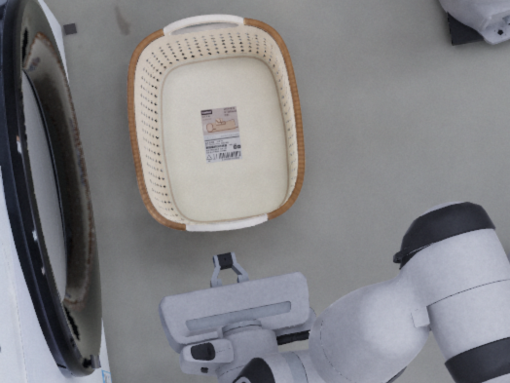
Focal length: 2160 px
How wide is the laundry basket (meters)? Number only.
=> 0.24
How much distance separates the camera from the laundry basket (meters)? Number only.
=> 3.15
